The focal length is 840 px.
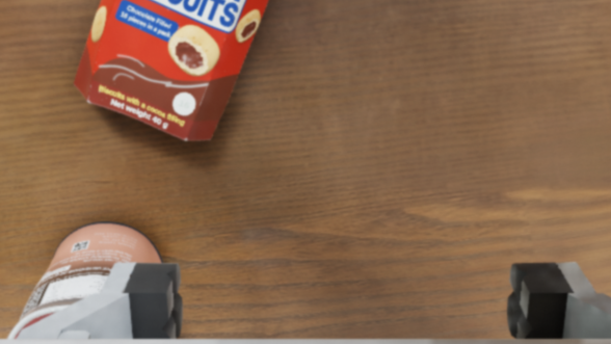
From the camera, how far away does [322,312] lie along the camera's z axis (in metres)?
0.510

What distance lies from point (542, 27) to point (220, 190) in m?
0.203

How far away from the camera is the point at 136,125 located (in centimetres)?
46.5

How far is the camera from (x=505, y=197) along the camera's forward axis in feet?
1.621

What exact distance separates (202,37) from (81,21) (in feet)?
0.259

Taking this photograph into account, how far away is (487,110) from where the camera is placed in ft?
1.562

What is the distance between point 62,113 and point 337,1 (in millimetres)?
162

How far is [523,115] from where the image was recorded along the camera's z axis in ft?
1.570

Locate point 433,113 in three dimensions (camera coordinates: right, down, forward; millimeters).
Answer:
(73, -33, 475)

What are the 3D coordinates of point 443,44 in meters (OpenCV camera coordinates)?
(0.076, -0.071, 0.462)

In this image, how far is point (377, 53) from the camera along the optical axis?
461mm

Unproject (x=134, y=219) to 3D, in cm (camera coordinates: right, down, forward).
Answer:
(-9.8, 2.7, 48.3)

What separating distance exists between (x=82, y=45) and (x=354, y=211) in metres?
0.179

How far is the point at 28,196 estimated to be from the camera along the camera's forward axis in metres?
0.474

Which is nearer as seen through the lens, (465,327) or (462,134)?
(462,134)

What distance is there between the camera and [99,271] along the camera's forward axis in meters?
0.423

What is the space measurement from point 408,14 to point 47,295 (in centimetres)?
23.8

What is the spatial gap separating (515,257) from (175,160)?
21.3cm

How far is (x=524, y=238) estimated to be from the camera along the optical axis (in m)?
0.503
